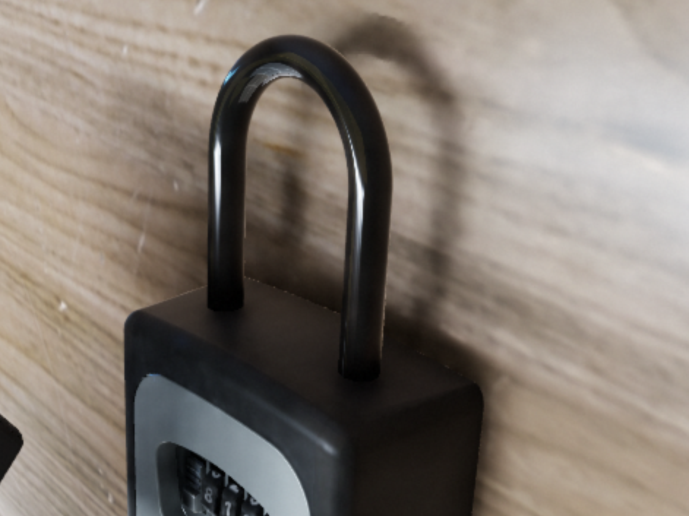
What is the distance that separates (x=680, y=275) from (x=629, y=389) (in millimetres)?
26

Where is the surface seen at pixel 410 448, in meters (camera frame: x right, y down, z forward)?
(0.014, 0.040, 0.201)

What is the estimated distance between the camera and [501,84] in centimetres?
19.5

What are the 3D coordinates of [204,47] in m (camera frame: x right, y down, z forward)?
(-0.038, -0.057, 0.264)

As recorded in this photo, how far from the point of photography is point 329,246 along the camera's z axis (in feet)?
0.793

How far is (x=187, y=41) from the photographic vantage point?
26.8 centimetres

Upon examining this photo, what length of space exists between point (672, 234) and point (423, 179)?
2.35 inches

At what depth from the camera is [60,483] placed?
1.272ft

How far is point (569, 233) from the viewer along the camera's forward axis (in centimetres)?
18.9

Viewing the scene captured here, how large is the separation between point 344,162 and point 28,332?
20.3cm

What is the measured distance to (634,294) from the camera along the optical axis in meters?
0.182

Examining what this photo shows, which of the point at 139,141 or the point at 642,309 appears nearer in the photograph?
the point at 642,309

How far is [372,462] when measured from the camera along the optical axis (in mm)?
195

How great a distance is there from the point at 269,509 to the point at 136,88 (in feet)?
0.466

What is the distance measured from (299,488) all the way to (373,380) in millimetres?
28

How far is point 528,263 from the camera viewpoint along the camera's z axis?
19.8 centimetres

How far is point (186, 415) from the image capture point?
228 mm

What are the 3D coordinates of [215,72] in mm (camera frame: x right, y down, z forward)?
(-35, -50, 262)

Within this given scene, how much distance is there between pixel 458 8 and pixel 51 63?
0.178 meters
